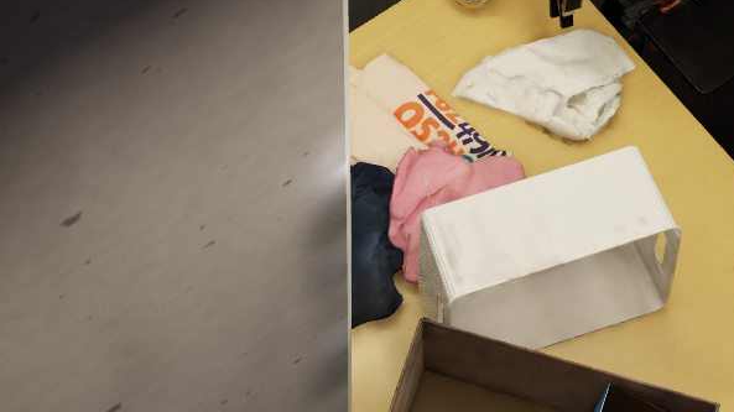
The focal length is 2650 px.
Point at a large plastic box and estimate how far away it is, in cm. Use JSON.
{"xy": [535, 264], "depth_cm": 401.5}
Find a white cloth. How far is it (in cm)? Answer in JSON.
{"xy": [579, 72], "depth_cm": 444.5}
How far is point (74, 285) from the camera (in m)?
2.66
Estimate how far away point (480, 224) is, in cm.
405.1
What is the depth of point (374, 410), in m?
4.20
